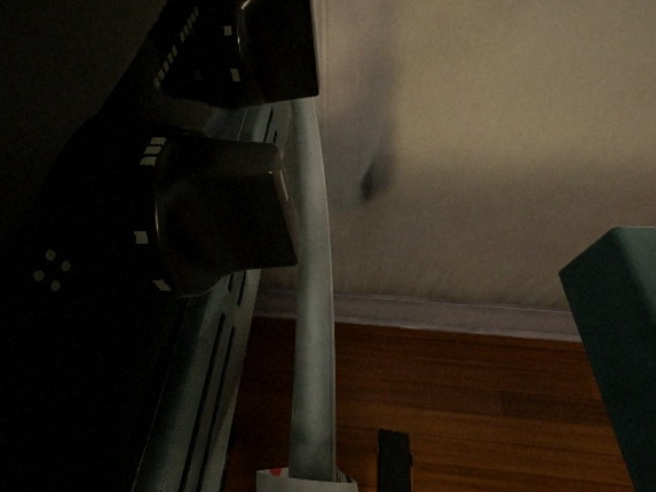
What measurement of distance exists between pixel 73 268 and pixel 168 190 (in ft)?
0.084

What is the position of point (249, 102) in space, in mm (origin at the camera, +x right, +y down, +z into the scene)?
(-36, -65, 151)

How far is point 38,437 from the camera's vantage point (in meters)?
0.061

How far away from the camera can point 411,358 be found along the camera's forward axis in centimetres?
89.7

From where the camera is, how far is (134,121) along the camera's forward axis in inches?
3.38

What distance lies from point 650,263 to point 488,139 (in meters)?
0.388

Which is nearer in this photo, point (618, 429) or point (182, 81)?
point (618, 429)

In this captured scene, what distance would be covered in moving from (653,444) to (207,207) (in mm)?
111

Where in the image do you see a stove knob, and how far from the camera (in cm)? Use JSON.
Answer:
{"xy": [263, 16], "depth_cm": 13.4}

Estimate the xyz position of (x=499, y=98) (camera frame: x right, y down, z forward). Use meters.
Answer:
(0.186, -0.160, 0.375)

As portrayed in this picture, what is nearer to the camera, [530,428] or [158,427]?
[158,427]

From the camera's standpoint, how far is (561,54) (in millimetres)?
333

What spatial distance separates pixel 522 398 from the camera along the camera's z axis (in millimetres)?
846

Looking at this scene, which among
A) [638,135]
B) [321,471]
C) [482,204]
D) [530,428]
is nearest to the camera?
[321,471]

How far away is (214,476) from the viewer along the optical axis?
0.505ft

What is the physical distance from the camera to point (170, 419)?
0.113 metres

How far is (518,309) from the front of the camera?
0.810 meters

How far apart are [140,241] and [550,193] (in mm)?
554
